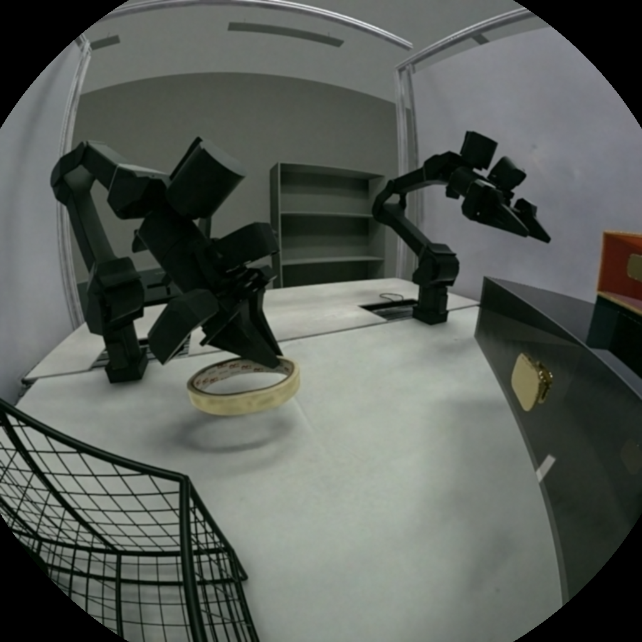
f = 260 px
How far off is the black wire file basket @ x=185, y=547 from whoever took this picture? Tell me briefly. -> The black wire file basket @ x=185, y=547 sits about 45 mm away.
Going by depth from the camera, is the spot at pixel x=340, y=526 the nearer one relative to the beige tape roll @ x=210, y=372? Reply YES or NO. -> YES
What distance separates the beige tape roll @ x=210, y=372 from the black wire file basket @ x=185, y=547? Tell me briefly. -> About 204 mm, straight-line.
